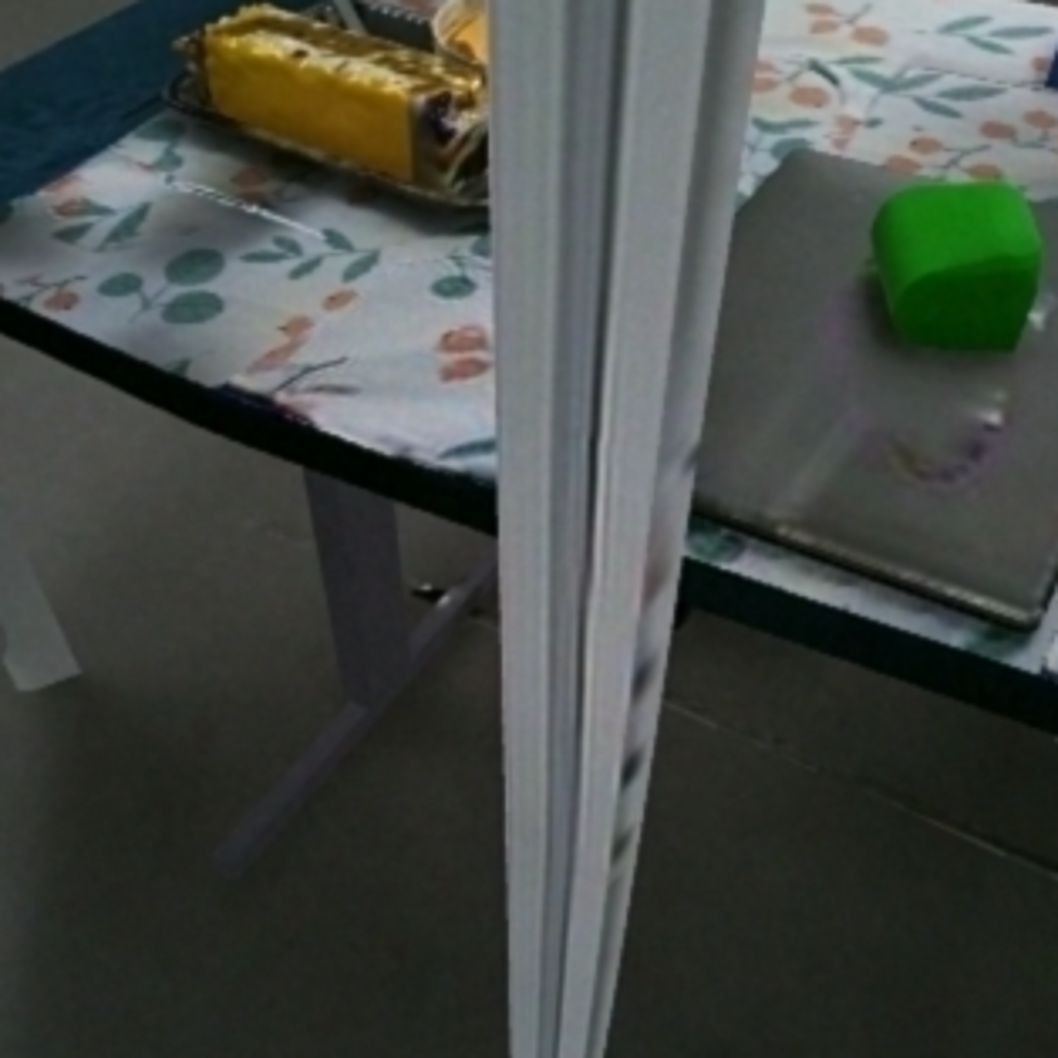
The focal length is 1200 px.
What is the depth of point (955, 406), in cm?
52.9
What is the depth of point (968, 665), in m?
0.458
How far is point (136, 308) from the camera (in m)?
0.613
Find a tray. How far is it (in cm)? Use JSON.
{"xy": [470, 200], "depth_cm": 63.7}
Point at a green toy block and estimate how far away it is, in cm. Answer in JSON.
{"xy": [965, 254], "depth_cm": 52.3}
